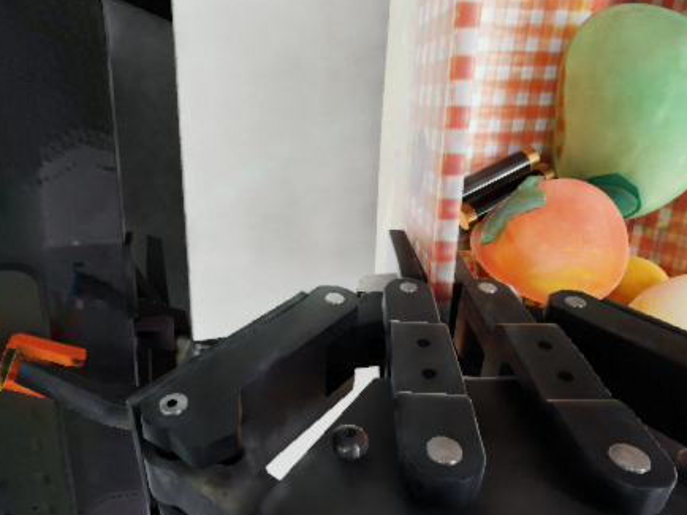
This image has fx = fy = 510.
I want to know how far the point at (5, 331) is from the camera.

26.5 cm

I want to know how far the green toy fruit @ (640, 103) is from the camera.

19.5 cm

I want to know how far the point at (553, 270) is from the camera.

19.4 cm

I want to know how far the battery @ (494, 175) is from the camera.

22.8 cm

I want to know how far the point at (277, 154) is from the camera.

24.7 cm

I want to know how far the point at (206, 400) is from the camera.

8.8 cm

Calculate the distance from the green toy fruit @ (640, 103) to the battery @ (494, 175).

5.5 cm

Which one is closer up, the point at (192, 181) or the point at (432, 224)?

the point at (432, 224)

